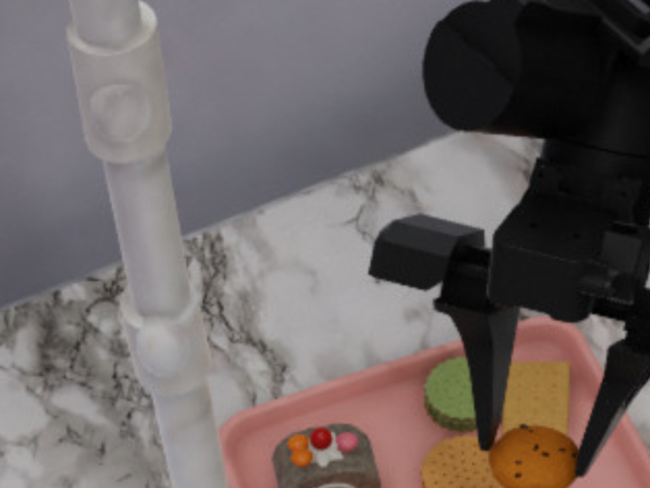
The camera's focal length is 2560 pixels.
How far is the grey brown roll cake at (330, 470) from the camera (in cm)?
139.6
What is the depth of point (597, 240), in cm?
113.9
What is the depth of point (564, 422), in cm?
144.8
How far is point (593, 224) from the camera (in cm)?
115.2
